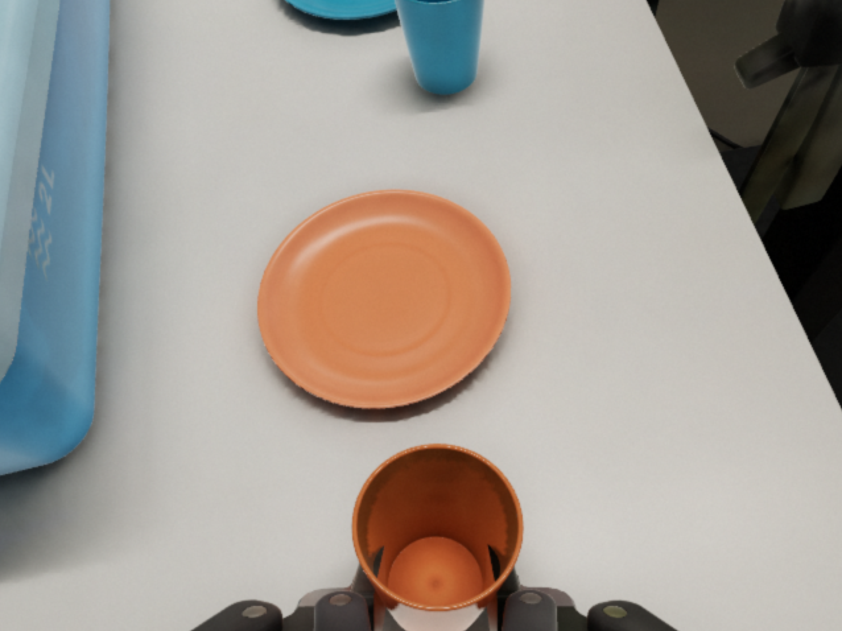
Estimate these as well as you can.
| gripper-frame vertical shift to the blue toy tumbler @ (445, 16) | 7.6 inches up |
| the orange toy saucer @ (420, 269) up/down offset (gripper frame) | 3.5 inches up |
| forward reach from the fingertips to the blue toy tumbler @ (445, 16) | 3.7 inches |
| forward reach from the fingertips to the orange toy saucer | 3.0 inches |
| sideways move to the orange toy saucer | 0.3 inches left |
